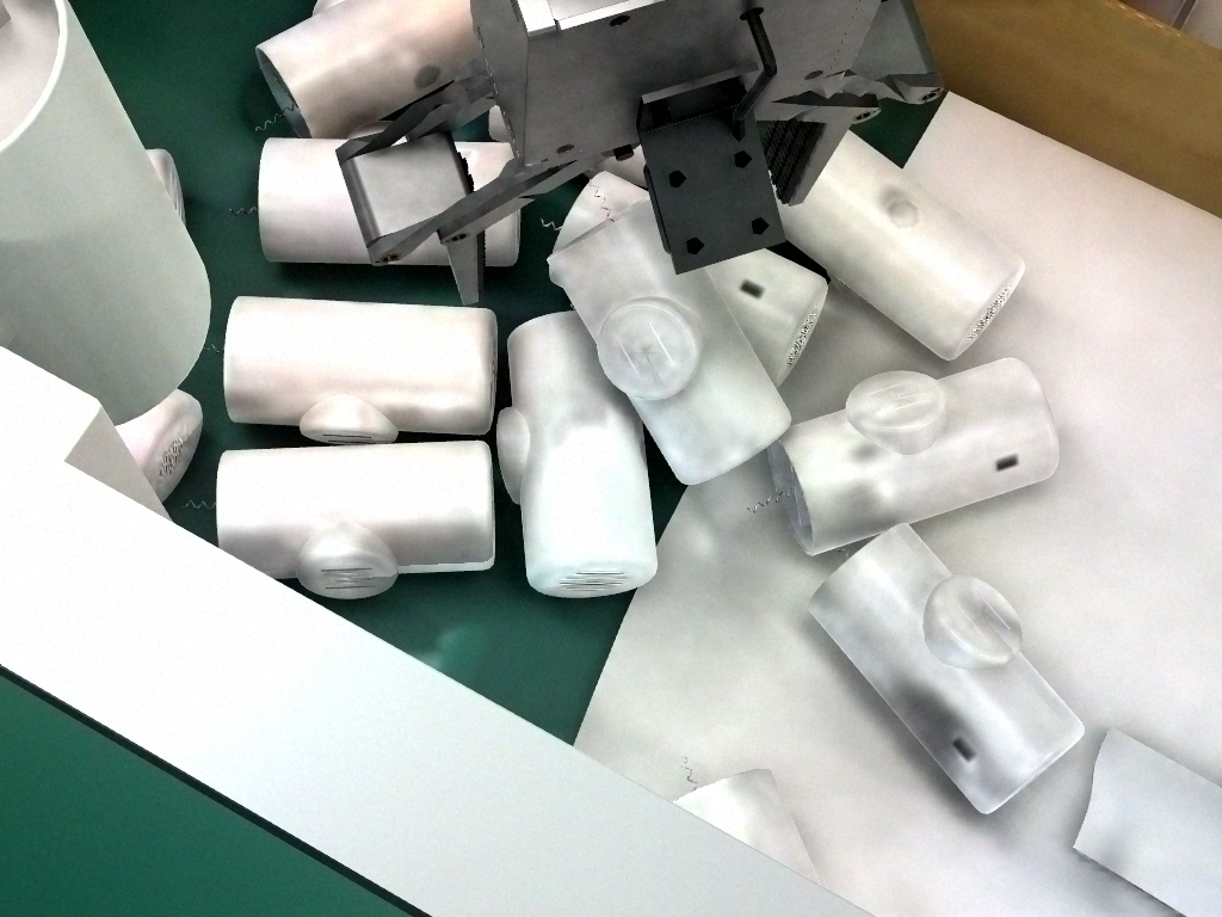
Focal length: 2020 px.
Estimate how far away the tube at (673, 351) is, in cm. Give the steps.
Physical span ≈ 9.3 cm
Endpoints: (598, 224), (739, 464)
Span in pixels = √((739 − 598)² + (464 − 224)²) = 278 px
Depth = focal length × physical span / span in pixels = 2020 × 9.3 / 278 = 67.6 cm
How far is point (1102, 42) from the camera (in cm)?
77.5
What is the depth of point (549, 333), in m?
0.702
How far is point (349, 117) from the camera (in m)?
0.749
